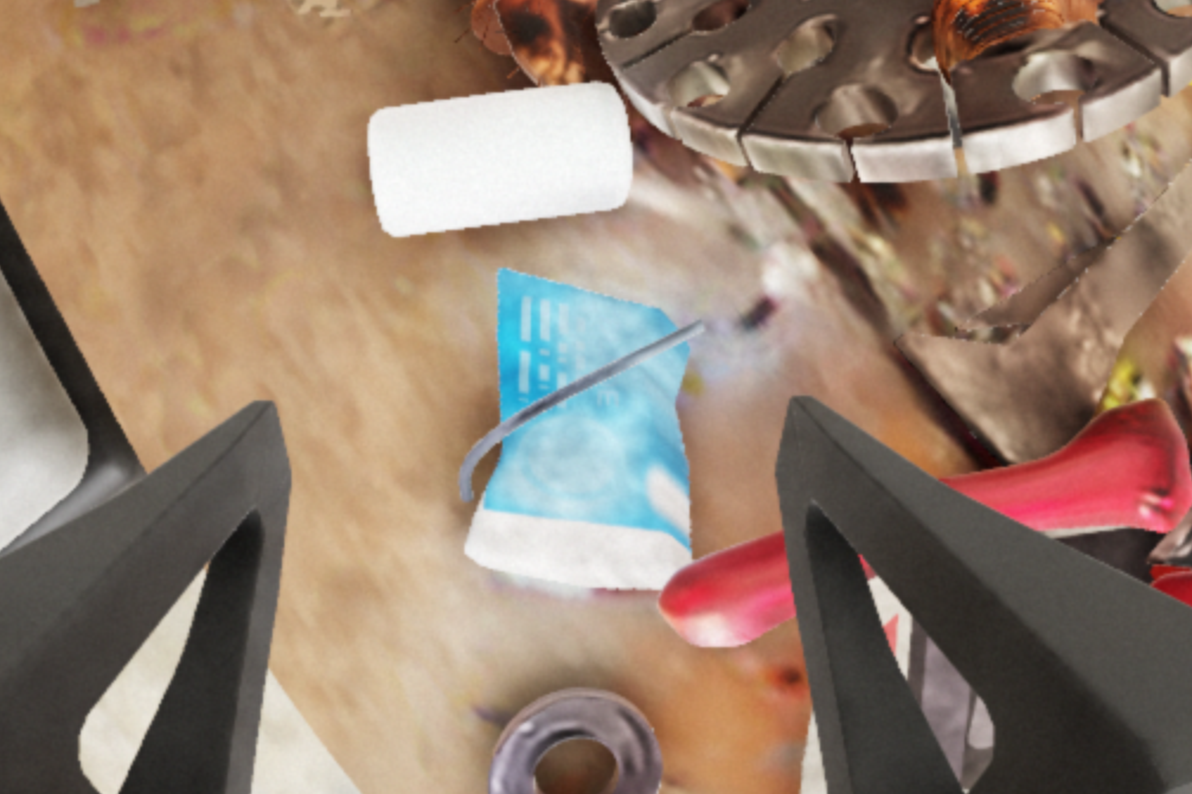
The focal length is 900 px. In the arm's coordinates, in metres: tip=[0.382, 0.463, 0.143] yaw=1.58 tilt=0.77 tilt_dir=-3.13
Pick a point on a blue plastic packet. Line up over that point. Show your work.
Blue plastic packet: at (600, 446)
Going straight down, the gripper lands at: (534, 452)
Gap right in the image ≈ 0.013 m
Gap up in the image ≈ 0.001 m
Image right, in the arm's axes = (cos(yaw), sin(yaw)) = (cos(1.58), sin(1.58)) = (-0.009, 1.000)
Image up, in the arm's axes = (-sin(yaw), cos(yaw)) = (-1.000, -0.009)
Move = gap right × image right + gap up × image up = 0.013 × (-0.009, 1.000) + 0.001 × (-1.000, -0.009) = (-0.001, 0.013) m
Goal = tip + move = (0.382, 0.463) + (-0.001, 0.013) = (0.381, 0.476) m
Distance to move = √((-0.001)² + 0.013²) = 0.013 m
Lined up already (within 0.02 m)? 0.013 < 0.02, so yes
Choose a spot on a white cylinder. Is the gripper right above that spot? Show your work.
White cylinder: at (517, 129)
Going straight down, the gripper lands at: (534, 452)
Gap right in the image ≈ -0.002 m
Gap up in the image ≈ 0.062 m
Image right, in the arm's axes = (cos(yaw), sin(yaw)) = (cos(1.58), sin(1.58)) = (-0.009, 1.000)
Image up, in the arm's axes = (-sin(yaw), cos(yaw)) = (-1.000, -0.009)
Move = gap right × image right + gap up × image up = -0.002 × (-0.009, 1.000) + 0.062 × (-1.000, -0.009) = (-0.062, -0.003) m
Goal = tip + move = (0.382, 0.463) + (-0.062, -0.003) = (0.320, 0.460) m
Distance to move = √((-0.062)² + (-0.003)²) = 0.062 m
Lined up (within 0.02 m)? 0.062 ≥ 0.02, so no
